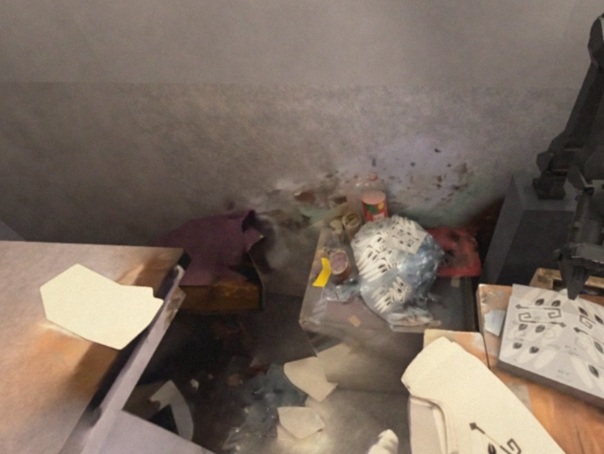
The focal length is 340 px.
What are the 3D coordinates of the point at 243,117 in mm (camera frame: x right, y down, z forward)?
(-171, -357, 1141)

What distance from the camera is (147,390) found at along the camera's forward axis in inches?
69.27

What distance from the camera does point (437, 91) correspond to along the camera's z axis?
850mm

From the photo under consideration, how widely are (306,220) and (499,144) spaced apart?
2.601 ft

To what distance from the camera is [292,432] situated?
1.429 metres

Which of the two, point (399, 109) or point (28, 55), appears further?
point (28, 55)

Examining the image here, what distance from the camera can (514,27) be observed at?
68.5 centimetres

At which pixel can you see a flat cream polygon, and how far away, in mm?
(81, 307), 921 mm

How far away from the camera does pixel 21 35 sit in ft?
3.918

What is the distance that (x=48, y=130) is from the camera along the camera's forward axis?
59.32 inches

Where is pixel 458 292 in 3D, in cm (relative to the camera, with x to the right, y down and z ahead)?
(53.7, 21.9, 105.2)

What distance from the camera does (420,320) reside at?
1012 mm

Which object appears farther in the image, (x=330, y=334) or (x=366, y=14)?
(x=330, y=334)

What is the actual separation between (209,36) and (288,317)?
4.441ft

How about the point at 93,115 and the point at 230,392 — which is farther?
the point at 230,392

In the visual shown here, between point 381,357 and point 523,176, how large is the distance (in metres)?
0.775

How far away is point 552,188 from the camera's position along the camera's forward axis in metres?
0.710

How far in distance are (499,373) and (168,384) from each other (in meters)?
1.591
